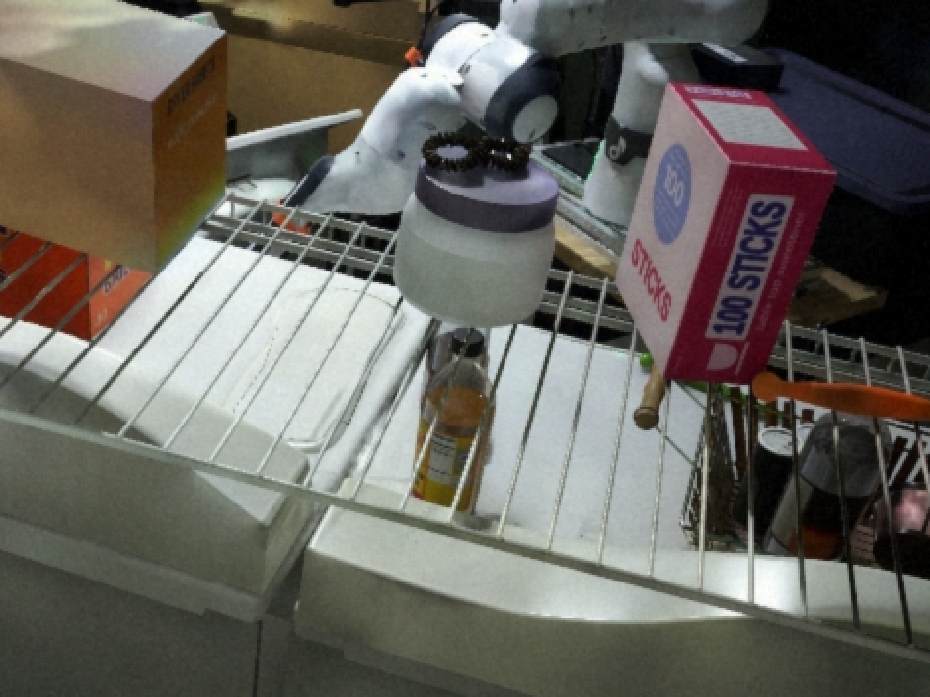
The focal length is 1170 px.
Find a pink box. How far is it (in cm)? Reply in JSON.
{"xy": [701, 281], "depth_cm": 67.9}
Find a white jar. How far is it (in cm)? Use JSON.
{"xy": [500, 273], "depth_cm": 71.1}
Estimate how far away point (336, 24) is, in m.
2.562
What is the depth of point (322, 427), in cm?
114.2
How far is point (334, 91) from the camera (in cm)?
265.4
